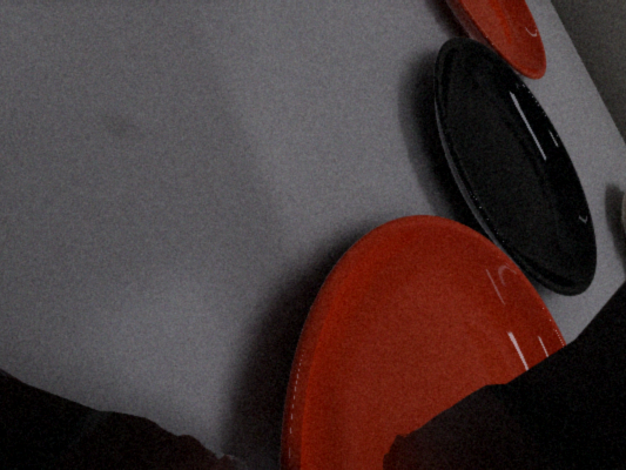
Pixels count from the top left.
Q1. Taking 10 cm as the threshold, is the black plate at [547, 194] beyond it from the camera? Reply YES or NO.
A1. YES

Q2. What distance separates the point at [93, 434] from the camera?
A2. About 3.3 cm

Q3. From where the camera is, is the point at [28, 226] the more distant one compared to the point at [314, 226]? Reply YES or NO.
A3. NO

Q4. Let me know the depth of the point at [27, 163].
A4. About 9.1 cm

